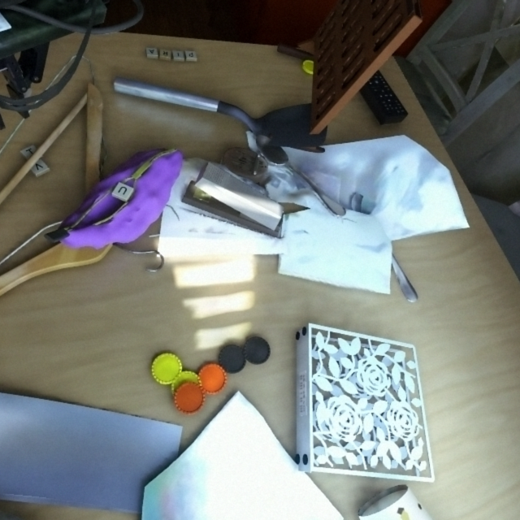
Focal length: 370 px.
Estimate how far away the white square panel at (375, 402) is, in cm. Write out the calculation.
Actual span ≈ 15.7 cm
Endpoints: (296, 402), (423, 402)
Span in the image = 423 - 296 = 127 px
Depth = focal length × actual span / span in the image = 370 × 15.7 / 127 = 45.7 cm
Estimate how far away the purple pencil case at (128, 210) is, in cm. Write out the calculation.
Actual span ≈ 7.8 cm
Endpoints: (100, 182), (146, 229)
Span in the image = √((146 - 100)² + (229 - 182)²) = 66 px
Depth = focal length × actual span / span in the image = 370 × 7.8 / 66 = 43.7 cm
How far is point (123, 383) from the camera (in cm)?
40.1
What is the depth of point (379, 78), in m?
0.725
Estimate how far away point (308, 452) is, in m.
0.382
